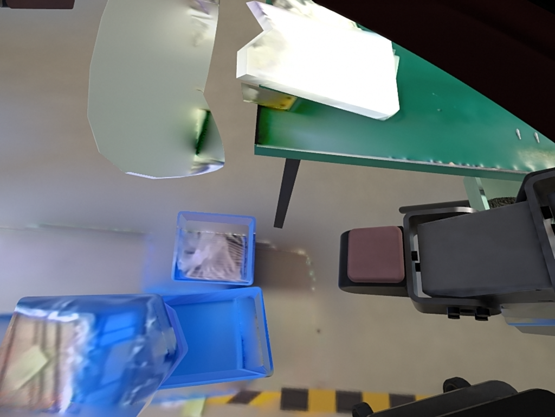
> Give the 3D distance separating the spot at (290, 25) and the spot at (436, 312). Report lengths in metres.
Roughly 0.739 metres
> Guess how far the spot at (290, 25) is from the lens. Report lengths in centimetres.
Roughly 67.9 centimetres
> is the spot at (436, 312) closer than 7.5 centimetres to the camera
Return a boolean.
False
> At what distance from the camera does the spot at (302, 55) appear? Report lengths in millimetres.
Roughly 642 millimetres
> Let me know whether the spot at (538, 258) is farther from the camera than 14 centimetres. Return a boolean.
False
